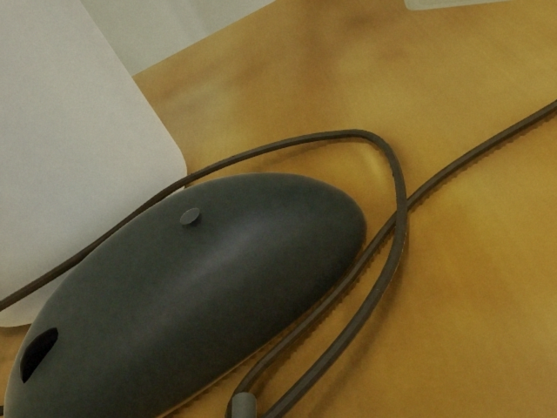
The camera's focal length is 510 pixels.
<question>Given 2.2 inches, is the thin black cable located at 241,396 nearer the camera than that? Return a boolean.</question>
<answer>false</answer>
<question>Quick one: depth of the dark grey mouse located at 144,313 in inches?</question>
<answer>4.7 inches</answer>
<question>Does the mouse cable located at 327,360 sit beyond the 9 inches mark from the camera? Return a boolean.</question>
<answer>false</answer>
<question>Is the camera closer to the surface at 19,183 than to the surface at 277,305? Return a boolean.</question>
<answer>false</answer>
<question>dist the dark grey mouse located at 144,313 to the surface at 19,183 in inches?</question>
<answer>2.5 inches</answer>
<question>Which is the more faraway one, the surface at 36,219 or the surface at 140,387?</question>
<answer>the surface at 36,219</answer>
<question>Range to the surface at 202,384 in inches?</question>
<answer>4.9 inches</answer>
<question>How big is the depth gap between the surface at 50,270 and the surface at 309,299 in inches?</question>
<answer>1.2 inches</answer>
